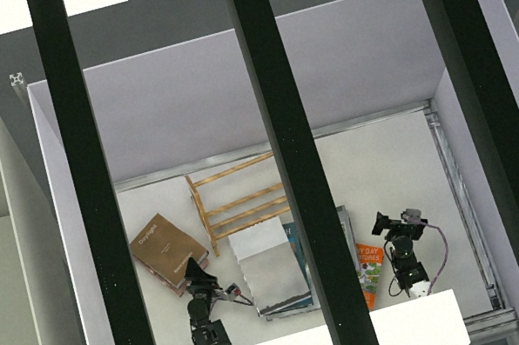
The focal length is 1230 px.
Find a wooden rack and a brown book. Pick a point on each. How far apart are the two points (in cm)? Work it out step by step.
Wooden rack: at (192, 189), depth ≈ 375.3 cm
Brown book: at (161, 239), depth ≈ 384.4 cm
Offset in the image plane ≈ 18.3 cm
Depth offset = 384.4 − 375.3 = 9.1 cm
Straight-line distance = √(offset in the image plane² + depth offset²) = √(18.3² + 9.1²) = 20.4 cm
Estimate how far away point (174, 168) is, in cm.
401.8
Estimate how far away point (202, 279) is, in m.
3.71
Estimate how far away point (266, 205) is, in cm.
391.5
